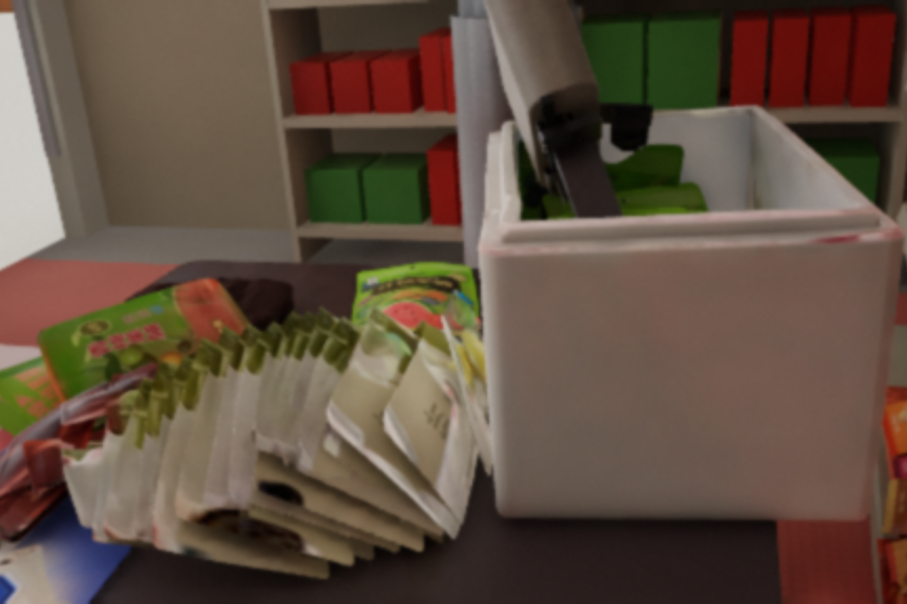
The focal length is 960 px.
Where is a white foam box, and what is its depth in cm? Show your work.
Position in the image: (767, 303)
Opposite edges: (483, 312), (895, 312)
Size in pixels = 895 − 483 = 412 px
Actual size ≈ 20.8 cm
Distance = focal length × actual size ÷ size in pixels = 960 × 20.8 ÷ 412 = 48.5 cm
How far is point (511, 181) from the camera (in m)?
0.585
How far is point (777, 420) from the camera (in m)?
0.518
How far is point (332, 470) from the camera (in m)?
0.541
